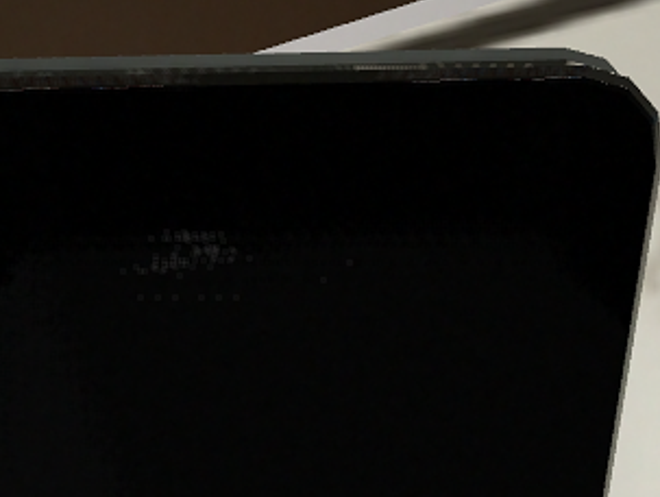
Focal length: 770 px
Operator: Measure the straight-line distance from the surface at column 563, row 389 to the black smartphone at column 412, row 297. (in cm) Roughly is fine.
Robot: Looks like 2 cm.
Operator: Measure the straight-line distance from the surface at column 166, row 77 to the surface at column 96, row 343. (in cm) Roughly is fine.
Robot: Looks like 3 cm.
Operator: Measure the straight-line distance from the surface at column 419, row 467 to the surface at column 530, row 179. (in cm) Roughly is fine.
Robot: Looks like 3 cm.
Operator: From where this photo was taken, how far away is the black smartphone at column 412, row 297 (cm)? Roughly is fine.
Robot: I'd estimate 8 cm.
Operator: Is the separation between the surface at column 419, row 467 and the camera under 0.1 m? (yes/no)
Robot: Yes
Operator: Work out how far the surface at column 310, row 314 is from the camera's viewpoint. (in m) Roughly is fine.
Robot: Roughly 0.08 m from the viewpoint.
